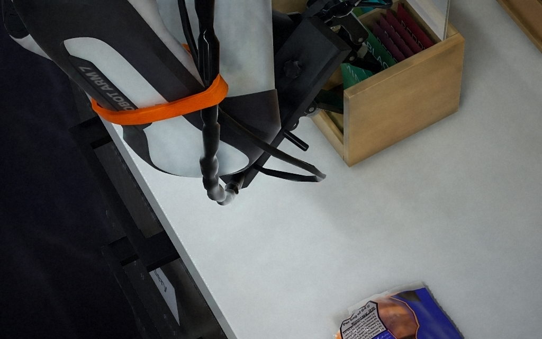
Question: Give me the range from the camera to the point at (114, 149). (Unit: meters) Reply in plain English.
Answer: The camera is 1.53 meters from the point at (114, 149).

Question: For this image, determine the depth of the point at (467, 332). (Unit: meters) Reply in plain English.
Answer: About 1.15 meters.

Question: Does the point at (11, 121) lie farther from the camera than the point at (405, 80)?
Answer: yes

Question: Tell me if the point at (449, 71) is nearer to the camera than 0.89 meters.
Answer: no

